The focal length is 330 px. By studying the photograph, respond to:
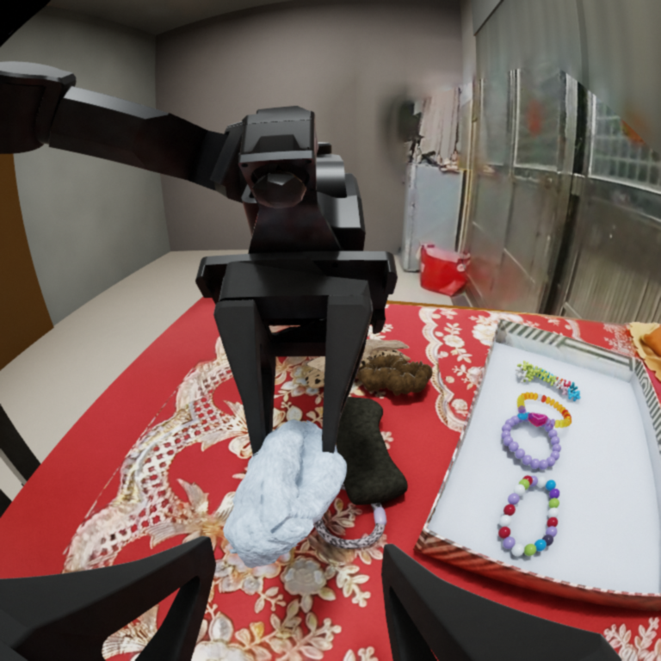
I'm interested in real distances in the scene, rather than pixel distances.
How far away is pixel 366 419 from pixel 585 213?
122.9cm

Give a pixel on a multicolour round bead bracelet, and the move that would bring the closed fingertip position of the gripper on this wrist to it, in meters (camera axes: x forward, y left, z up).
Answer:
(551, 485), offset (0.124, -0.198, -0.058)

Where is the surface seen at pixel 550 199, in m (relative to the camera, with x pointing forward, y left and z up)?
(1.178, -1.003, 0.599)

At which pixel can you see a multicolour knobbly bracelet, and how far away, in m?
[545,378], 0.339 m

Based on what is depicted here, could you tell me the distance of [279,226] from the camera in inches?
5.61

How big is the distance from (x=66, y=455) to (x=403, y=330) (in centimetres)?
45.8

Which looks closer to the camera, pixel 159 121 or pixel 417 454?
pixel 417 454

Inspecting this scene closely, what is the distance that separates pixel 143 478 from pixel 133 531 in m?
0.055

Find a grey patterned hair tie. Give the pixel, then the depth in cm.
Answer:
[320,529], 20.6 cm

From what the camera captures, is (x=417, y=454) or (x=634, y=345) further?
(x=634, y=345)

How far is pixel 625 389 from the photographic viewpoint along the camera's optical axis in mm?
318

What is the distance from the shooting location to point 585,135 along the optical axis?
0.802 meters

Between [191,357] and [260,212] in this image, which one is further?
[191,357]

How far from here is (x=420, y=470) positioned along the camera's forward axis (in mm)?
259

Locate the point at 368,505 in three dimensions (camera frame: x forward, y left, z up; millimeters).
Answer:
(231, -30, -137)

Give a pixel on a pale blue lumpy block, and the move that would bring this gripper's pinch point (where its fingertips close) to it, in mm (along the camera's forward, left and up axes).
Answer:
[299,496], offset (12, -1, 18)

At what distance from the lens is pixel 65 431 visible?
120.8 cm

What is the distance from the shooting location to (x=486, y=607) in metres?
0.039

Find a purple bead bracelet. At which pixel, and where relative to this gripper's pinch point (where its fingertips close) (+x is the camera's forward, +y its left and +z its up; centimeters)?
(553, 456), offset (15.2, -21.8, -4.4)

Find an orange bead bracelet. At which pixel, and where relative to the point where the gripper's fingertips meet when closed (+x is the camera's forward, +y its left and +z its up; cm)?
(533, 416), offset (18.6, -21.1, -1.2)

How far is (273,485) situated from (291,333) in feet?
0.340

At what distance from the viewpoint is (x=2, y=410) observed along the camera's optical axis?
0.311 meters

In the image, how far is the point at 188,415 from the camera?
316mm
